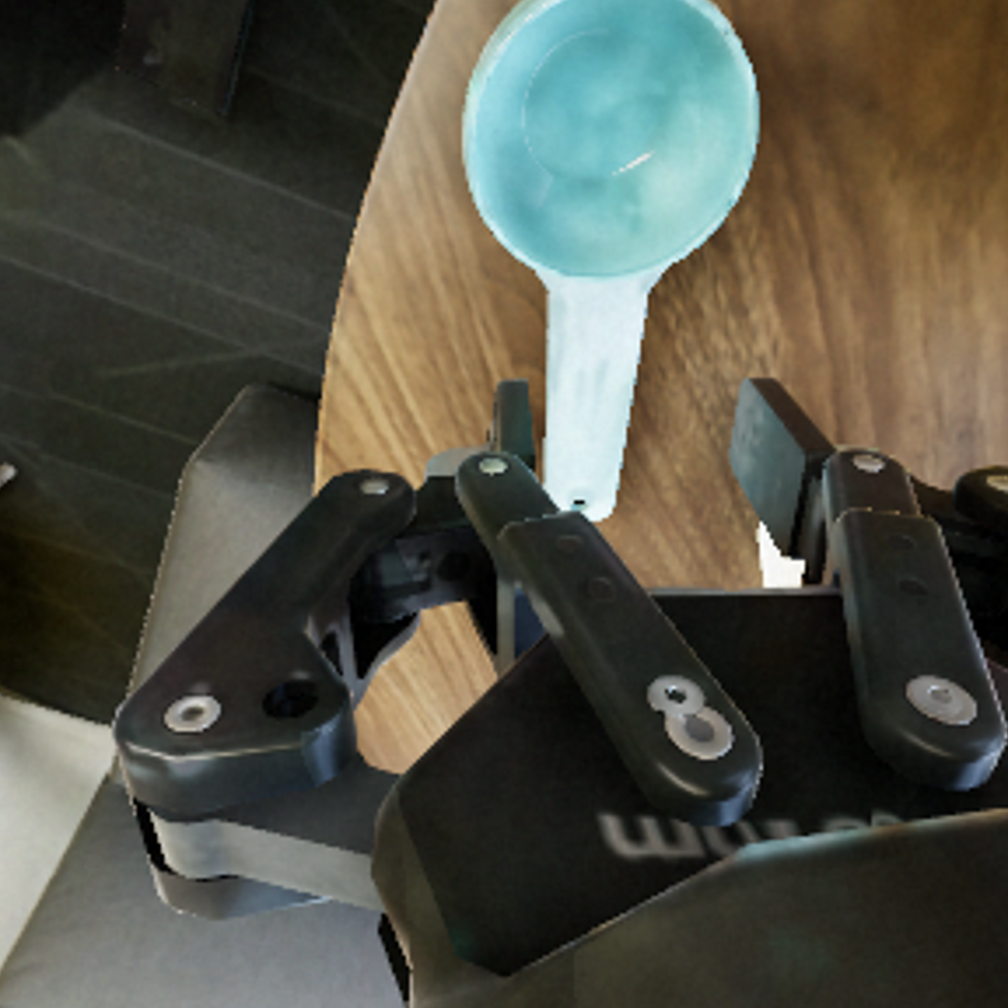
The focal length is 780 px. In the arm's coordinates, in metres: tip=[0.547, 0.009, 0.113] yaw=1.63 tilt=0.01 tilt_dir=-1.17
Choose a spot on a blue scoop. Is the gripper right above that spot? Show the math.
Blue scoop: at (652, 148)
Spot straight below the gripper: (609, 365)
Offset right in the picture ~ 0.009 m
Offset up in the picture ~ 0.049 m
Picture right, in the arm's axes = (cos(yaw), sin(yaw)) = (cos(1.63), sin(1.63)) = (-0.059, 0.998)
Picture up, in the arm's axes = (-sin(yaw), cos(yaw)) = (-0.998, -0.059)
Move = offset right * picture right + offset up * picture up = 0.009 * (-0.059, 0.998) + 0.049 * (-0.998, -0.059) = (-0.049, 0.006) m
Goal = tip + move = (0.547, 0.009) + (-0.049, 0.006) = (0.498, 0.015) m
Distance to move = sqrt((-0.049)**2 + 0.006**2) = 0.049 m
Lined up (within 0.02 m)? 0.049 >= 0.02, so no
